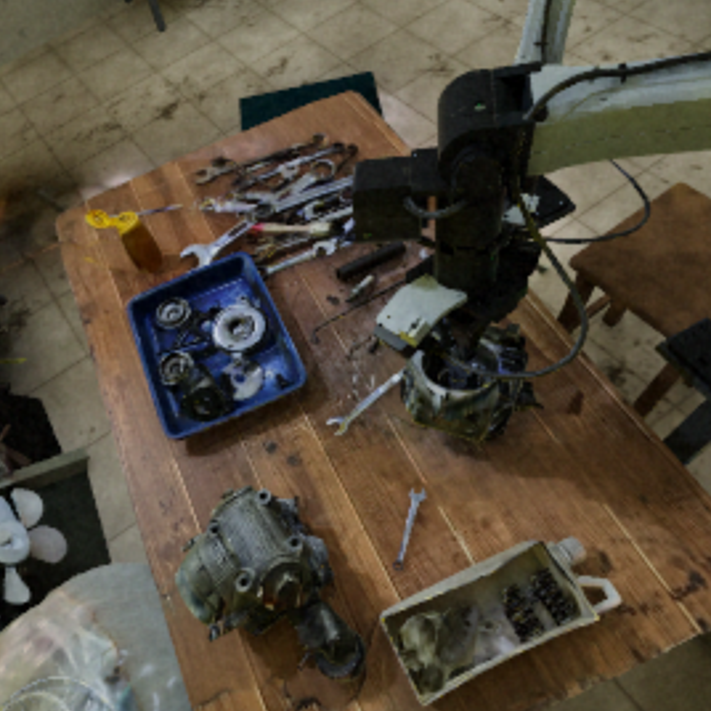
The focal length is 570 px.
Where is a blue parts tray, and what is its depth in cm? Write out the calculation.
Pixel: (221, 279)
Edge pixels: (144, 373), (279, 315)
Apparent span = √((279 − 144)² + (373 − 315)²) = 147 px
Real span ≈ 21.8 cm
Depth = focal length × real span ÷ apparent span = 570 × 21.8 ÷ 147 = 84.5 cm
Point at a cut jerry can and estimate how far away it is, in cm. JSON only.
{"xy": [470, 587], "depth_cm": 65.7}
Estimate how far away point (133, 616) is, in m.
0.911
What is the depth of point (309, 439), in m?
0.783
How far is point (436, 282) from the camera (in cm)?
54.3
